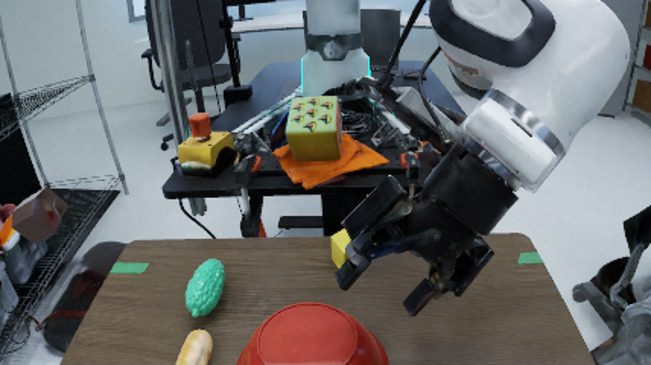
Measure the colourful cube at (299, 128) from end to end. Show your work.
Actual span ≈ 10.8 cm
Edge pixels: (274, 128), (341, 128)
Span in the image = 341 - 274 = 67 px
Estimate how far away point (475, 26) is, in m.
0.28
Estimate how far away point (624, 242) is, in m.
1.65
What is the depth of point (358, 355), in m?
0.36
